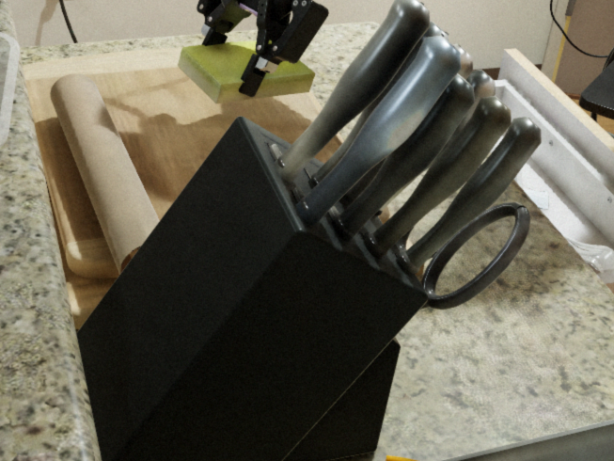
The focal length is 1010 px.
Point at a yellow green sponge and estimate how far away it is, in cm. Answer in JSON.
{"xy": [225, 62], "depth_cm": 95.0}
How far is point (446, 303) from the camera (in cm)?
62.9
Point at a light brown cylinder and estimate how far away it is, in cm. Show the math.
Pixel: (118, 172)
Endpoints: (82, 178), (130, 159)
Apparent span = sqrt((130 - 82)^2 + (178 - 159)^2) = 52 px
Physical span ≈ 4.4 cm
Distance = focal length * physical span / apparent span = 1010 * 4.4 / 52 = 85.5 cm
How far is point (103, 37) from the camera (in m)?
2.49
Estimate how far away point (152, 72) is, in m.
1.08
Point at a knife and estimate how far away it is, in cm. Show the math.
Pixel: (404, 111)
Endpoints: (303, 218), (453, 46)
Apparent span = sqrt((453 - 303)^2 + (218 - 46)^2) = 228 px
Physical span ≈ 12.5 cm
Distance = focal length * physical span / apparent span = 1010 * 12.5 / 228 = 55.4 cm
